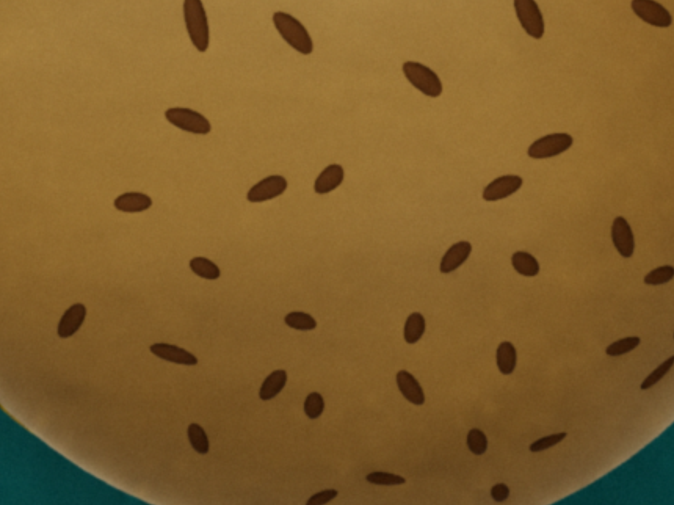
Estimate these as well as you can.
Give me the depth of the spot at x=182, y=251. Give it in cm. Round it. about 9 cm
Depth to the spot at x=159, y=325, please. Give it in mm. about 93 mm
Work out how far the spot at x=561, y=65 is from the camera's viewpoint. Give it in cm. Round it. about 8 cm
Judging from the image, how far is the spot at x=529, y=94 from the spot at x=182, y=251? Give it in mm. about 22 mm
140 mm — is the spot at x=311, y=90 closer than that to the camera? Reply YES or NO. YES
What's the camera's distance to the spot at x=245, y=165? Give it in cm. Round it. about 9 cm
